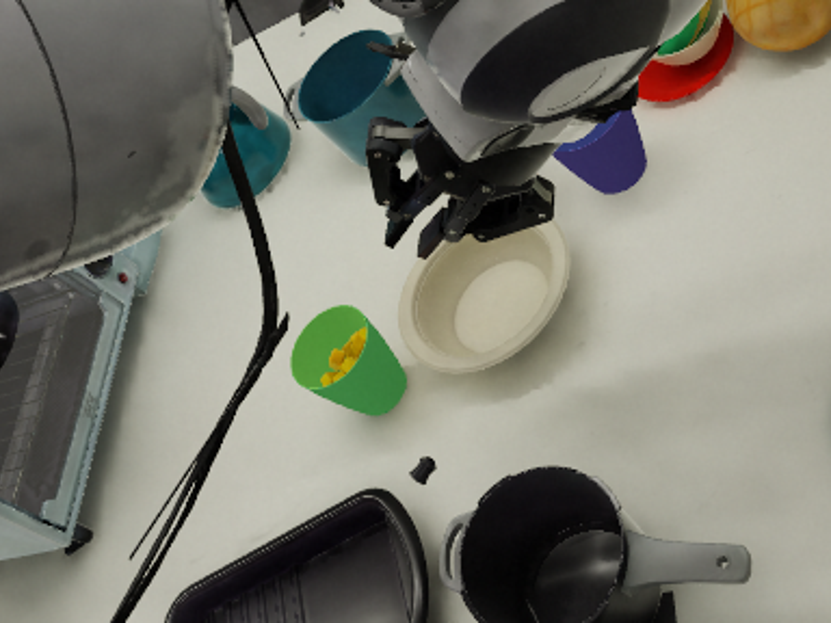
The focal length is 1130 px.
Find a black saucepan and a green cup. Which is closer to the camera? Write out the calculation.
Black saucepan: pixel (581, 539), depth ≈ 79.6 cm
Green cup: pixel (375, 377), depth ≈ 91.6 cm
Depths: 79.6 < 91.6
Answer: black saucepan
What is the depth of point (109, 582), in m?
1.04
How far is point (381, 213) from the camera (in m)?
1.10
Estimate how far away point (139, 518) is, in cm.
106.3
